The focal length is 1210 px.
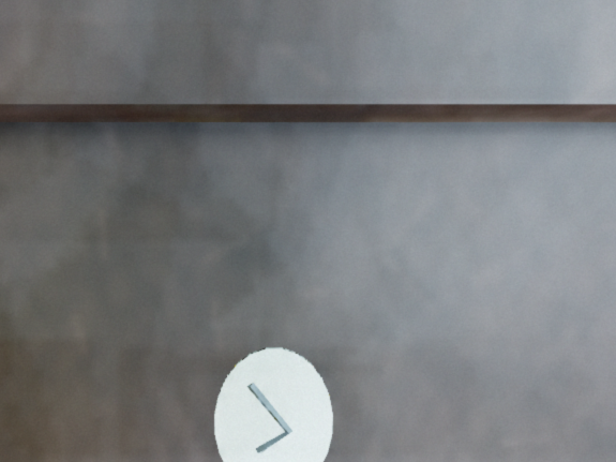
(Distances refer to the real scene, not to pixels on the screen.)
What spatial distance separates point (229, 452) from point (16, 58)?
28 millimetres

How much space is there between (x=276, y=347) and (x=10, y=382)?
16 millimetres

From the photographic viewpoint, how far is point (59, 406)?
73 mm

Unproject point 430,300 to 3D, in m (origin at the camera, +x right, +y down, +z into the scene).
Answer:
(0.007, 0.004, 0.071)

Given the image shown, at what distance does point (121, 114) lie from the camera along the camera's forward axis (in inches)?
2.46

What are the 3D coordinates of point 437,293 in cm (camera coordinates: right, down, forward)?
(0.8, 0.4, 7.1)

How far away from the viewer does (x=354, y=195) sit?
6.8 cm

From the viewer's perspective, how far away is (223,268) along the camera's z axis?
0.229ft

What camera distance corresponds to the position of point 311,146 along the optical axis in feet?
0.22

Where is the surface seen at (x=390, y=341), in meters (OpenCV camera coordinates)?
(0.005, 0.007, 0.072)

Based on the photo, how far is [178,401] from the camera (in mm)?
73

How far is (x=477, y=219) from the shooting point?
2.72 inches

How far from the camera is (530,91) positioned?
0.06m

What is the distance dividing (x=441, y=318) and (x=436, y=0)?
0.02m

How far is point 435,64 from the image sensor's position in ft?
0.20
